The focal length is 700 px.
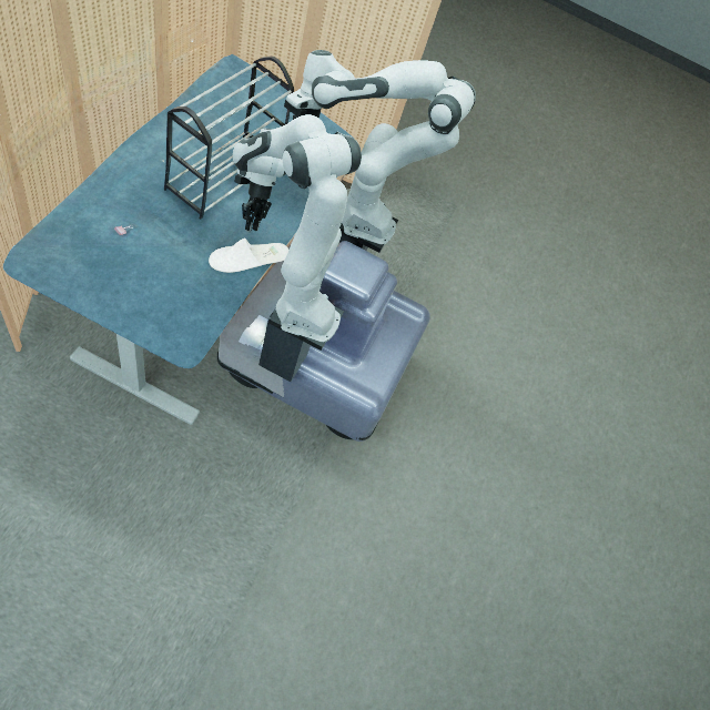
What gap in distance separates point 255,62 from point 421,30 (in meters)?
0.86

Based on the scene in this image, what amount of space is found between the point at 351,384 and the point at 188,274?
2.477 ft

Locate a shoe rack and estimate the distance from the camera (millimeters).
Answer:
[205, 178], 2362 millimeters

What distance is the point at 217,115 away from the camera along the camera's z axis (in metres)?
2.81

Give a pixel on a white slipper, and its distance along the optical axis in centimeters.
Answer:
(245, 255), 247.8 centimeters

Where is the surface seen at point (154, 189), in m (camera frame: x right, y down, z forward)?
(-0.732, -0.606, 2.566)

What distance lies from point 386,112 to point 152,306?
5.372ft

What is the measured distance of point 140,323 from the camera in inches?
90.02

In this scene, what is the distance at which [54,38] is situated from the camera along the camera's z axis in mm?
2455

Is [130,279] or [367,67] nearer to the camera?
[130,279]

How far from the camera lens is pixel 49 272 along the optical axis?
2306 mm

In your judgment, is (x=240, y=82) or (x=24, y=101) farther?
(x=240, y=82)

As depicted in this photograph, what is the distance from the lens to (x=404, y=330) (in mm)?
2934

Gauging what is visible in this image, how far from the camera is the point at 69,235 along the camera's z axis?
7.844 ft

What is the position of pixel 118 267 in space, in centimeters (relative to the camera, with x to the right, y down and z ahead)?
(-80.0, -29.4, 237.0)

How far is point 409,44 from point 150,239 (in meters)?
1.44

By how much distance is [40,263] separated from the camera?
231.5 centimetres

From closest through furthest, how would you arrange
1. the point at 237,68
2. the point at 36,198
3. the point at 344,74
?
the point at 344,74 → the point at 36,198 → the point at 237,68

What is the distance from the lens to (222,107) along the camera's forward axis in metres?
2.84
